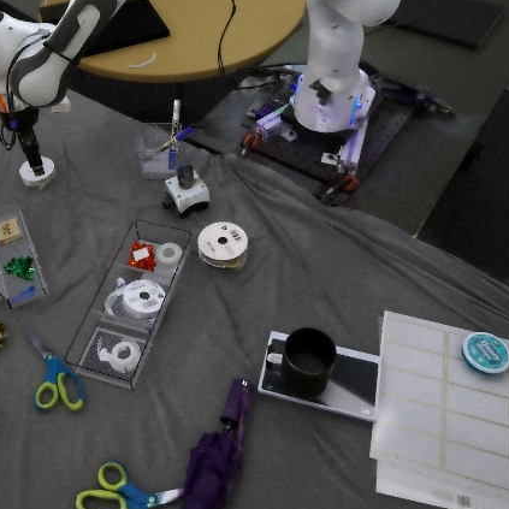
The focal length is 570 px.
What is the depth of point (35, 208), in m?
1.29
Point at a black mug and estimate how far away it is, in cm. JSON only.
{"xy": [306, 344], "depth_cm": 95.3}
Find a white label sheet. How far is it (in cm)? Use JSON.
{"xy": [416, 436], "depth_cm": 90.9}
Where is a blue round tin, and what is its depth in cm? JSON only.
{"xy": [498, 356], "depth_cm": 97.0}
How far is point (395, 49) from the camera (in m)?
1.64
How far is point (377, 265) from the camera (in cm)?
113.9
